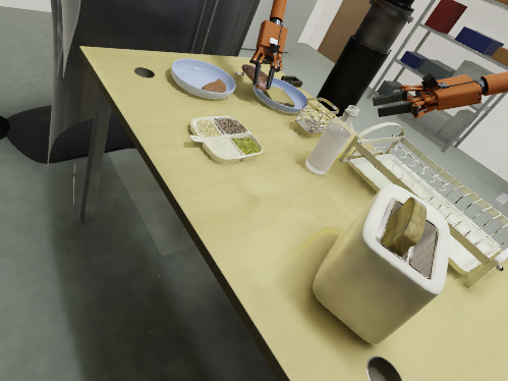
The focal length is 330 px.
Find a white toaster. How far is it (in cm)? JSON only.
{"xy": [378, 288], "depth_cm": 48.1}
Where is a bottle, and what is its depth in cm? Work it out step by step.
Position in the image: (332, 140)
Opposite edges: (311, 172), (355, 106)
Span in the image = √((355 - 311)² + (172 - 106)²) = 79 px
Physical span ≈ 19.9 cm
Depth = focal length × physical span / span in the image = 330 × 19.9 / 79 = 83.1 cm
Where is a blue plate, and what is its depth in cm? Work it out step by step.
Position in the image: (195, 77)
Opposite edges: (171, 68), (233, 89)
Span in the image = √((233 - 171)² + (89 - 68)²) = 65 px
Physical span ≈ 21.0 cm
Depth = focal length × physical span / span in the image = 330 × 21.0 / 65 = 106.6 cm
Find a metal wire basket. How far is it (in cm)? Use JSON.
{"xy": [318, 131], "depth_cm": 105.0}
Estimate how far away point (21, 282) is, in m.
1.112
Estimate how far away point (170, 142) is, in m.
0.770
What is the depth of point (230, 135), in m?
0.846
